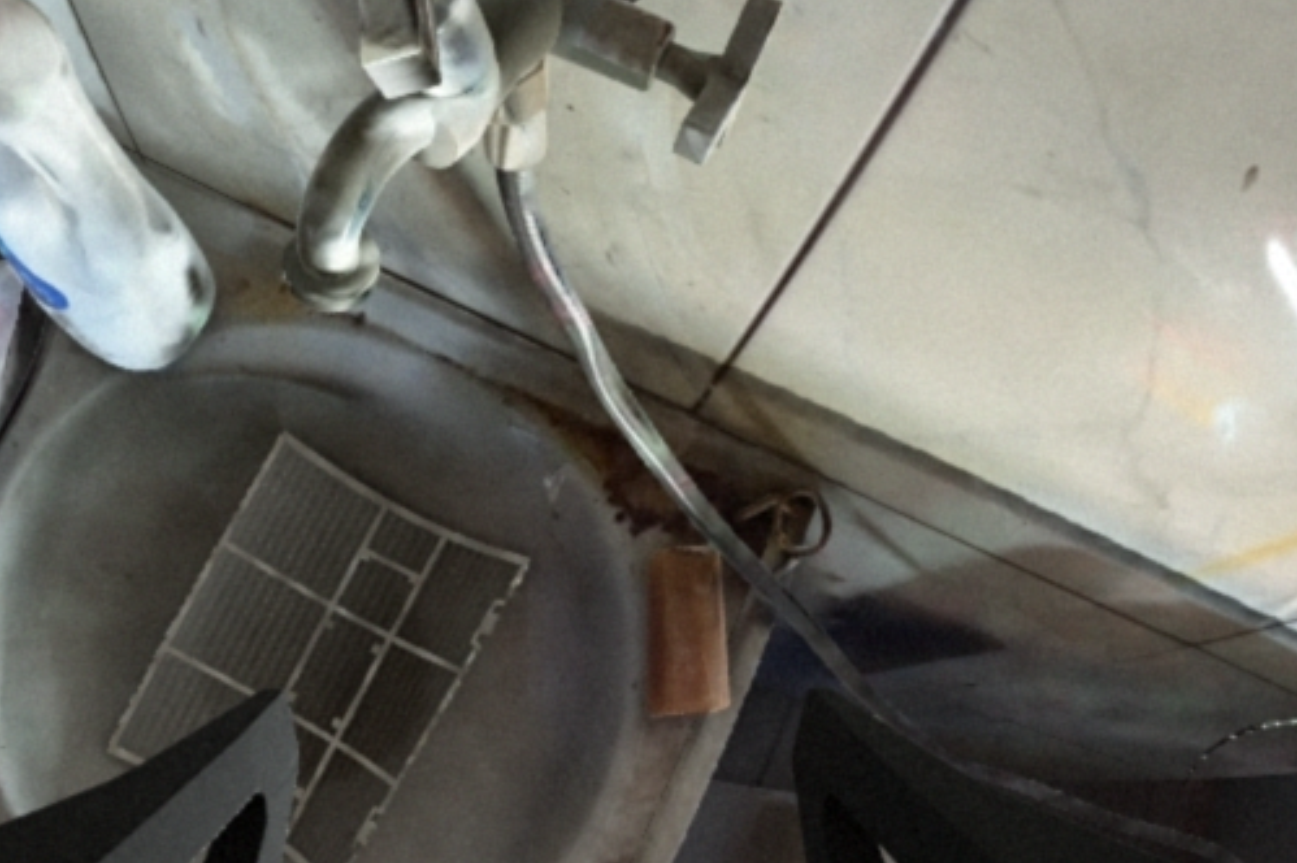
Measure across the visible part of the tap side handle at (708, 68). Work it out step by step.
True size ≈ 2.6 cm
Edge pixels: (665, 49), (747, 85)
Apparent size = √((747 − 665)² + (85 − 49)²) = 90 px
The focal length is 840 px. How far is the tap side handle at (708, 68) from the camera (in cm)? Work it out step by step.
Distance = focal length × true size ÷ apparent size = 840 × 2.6 ÷ 90 = 24.3 cm
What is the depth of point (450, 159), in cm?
20.8
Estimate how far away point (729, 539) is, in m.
0.46
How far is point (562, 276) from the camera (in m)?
0.35
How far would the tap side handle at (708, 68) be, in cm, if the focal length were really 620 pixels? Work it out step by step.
Distance = focal length × true size ÷ apparent size = 620 × 2.6 ÷ 90 = 17.9 cm
